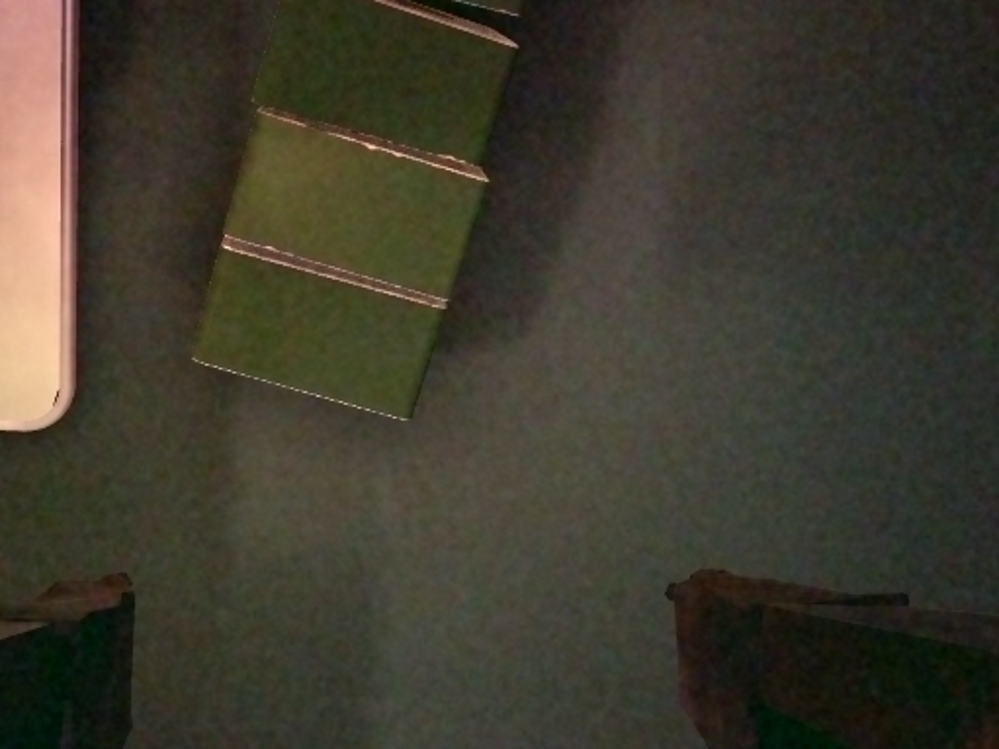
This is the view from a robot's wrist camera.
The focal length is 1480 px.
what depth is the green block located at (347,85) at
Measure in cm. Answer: 22.6 cm
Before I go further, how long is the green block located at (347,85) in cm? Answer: 3.7 cm
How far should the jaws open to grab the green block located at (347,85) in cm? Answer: 2.3 cm
